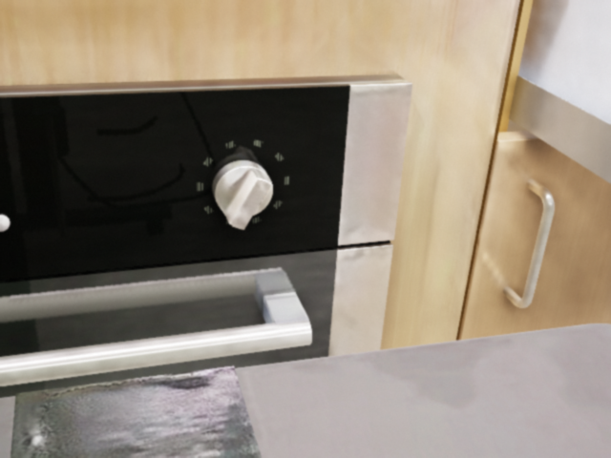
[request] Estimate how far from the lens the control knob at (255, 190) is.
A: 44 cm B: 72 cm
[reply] A
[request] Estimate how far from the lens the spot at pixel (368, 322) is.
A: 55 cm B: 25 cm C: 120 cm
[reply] A
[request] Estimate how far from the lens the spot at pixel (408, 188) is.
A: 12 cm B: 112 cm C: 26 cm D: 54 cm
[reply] D
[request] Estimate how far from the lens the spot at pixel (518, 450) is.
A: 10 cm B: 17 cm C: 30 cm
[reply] B
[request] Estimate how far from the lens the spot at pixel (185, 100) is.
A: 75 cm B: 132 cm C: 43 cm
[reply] C
